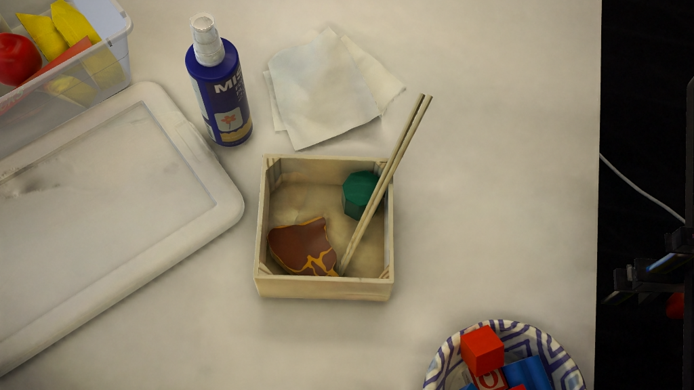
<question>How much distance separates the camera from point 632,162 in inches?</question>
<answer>64.1 inches.</answer>
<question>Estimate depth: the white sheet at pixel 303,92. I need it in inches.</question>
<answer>30.4 inches.</answer>
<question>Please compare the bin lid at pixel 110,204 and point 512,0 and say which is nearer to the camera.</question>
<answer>The bin lid at pixel 110,204.</answer>
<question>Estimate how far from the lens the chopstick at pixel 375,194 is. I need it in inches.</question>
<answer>27.4 inches.</answer>
